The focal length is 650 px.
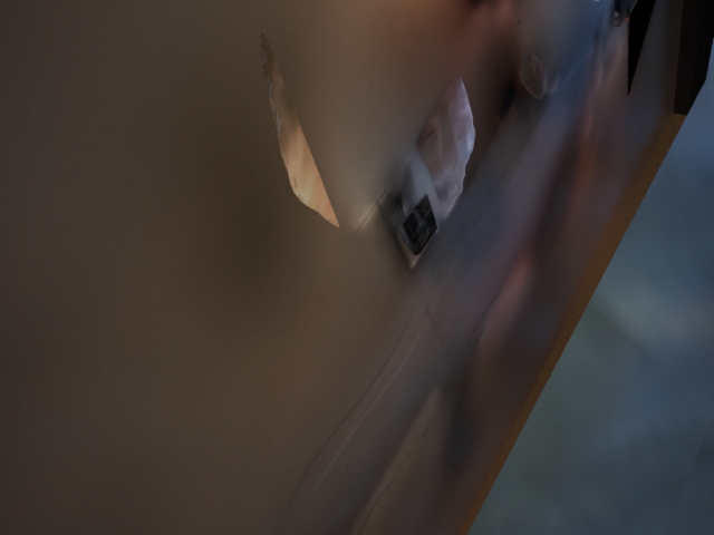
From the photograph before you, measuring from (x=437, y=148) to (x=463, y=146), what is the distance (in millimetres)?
96

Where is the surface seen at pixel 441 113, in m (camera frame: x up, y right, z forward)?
(0.245, 0.134, 1.030)

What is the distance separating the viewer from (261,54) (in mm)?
698

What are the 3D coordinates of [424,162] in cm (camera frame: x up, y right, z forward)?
(17.0, 10.9, 104.5)

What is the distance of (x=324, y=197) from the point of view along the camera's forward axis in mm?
862

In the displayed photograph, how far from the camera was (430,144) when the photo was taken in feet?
3.358

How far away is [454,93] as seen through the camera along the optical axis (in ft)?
3.422

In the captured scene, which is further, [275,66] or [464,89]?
[464,89]

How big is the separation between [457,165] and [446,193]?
5.2 centimetres

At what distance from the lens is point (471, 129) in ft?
3.698

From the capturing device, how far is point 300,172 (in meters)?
0.808

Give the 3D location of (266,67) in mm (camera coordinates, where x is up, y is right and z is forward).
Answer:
(219, -99, 709)

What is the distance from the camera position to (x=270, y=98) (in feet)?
2.390

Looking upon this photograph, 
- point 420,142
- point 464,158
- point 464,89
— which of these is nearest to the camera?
point 420,142

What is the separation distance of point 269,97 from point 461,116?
455 millimetres

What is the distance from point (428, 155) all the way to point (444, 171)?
64 mm

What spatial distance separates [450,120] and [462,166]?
106mm

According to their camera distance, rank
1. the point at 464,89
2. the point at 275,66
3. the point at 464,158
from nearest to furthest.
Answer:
the point at 275,66, the point at 464,89, the point at 464,158

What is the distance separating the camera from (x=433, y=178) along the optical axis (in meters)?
1.080

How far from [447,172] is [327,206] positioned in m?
0.309

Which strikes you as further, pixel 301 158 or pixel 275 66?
pixel 301 158

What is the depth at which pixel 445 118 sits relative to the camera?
104.3 centimetres

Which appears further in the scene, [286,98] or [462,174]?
[462,174]
